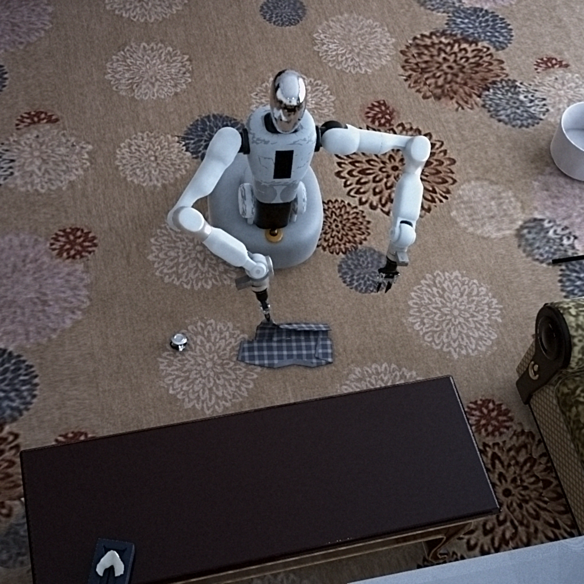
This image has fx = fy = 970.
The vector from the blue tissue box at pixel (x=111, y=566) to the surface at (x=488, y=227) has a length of 8 feet.
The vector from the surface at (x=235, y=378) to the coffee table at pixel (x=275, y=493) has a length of 3 feet.
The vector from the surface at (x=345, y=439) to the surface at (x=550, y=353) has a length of 3 feet.
